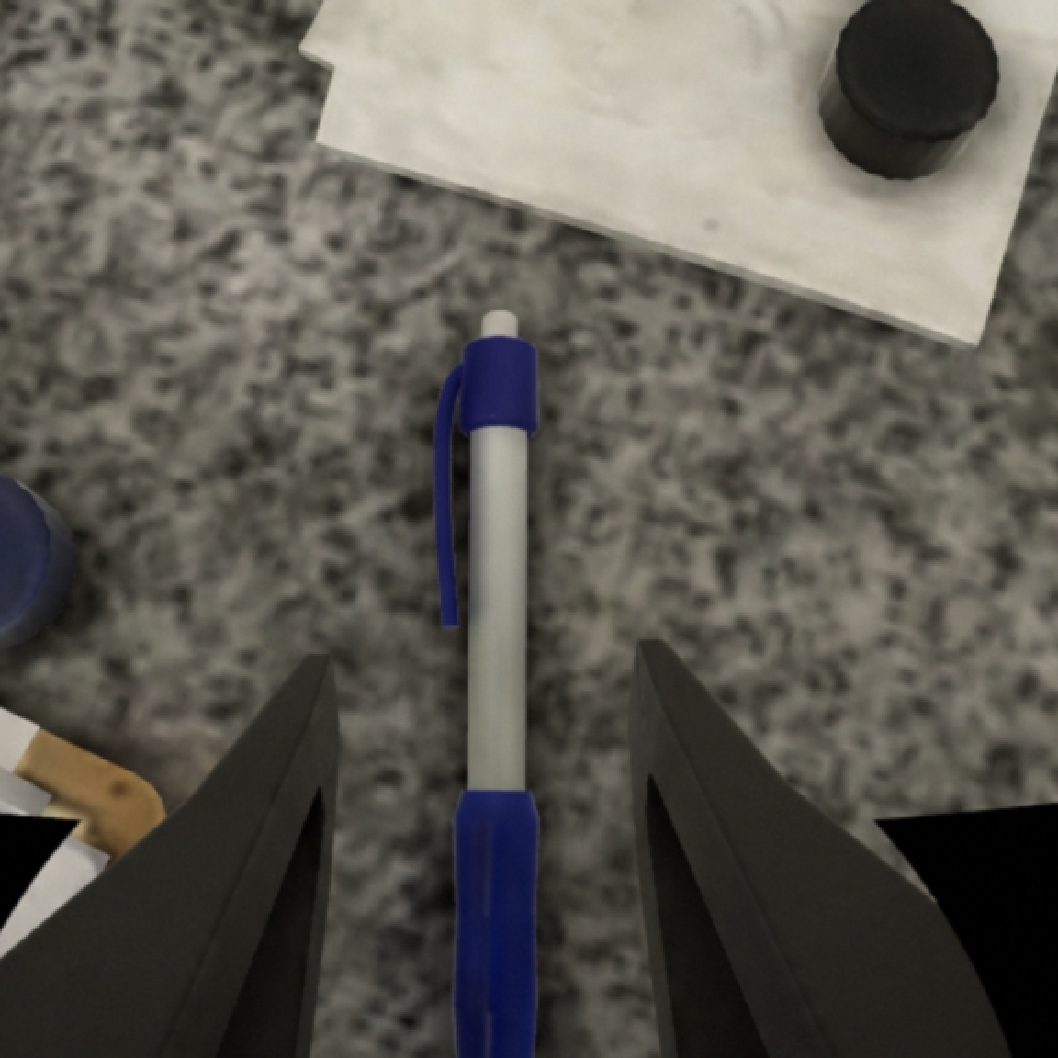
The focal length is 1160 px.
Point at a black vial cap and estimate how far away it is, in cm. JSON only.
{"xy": [917, 90], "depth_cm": 18.2}
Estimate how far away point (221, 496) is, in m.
0.185
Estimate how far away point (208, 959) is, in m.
0.079
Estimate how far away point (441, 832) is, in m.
0.174
